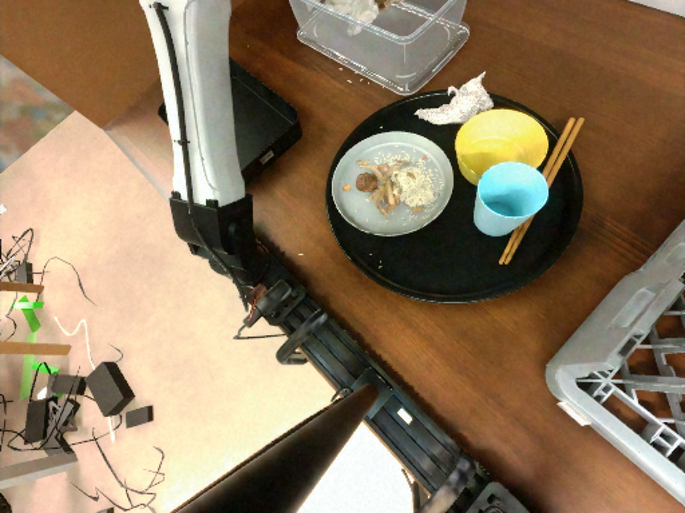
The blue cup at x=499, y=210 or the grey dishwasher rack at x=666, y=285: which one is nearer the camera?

The grey dishwasher rack.

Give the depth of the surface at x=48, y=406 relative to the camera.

1.269 metres.

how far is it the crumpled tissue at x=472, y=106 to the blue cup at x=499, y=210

0.183 metres.

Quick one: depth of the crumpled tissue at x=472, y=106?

0.489 metres.

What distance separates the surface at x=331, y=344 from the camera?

0.412 metres.

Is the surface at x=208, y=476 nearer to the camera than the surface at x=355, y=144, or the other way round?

The surface at x=355, y=144.

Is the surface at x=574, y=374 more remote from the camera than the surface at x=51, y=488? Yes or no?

No.

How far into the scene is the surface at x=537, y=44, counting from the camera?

0.532 metres.

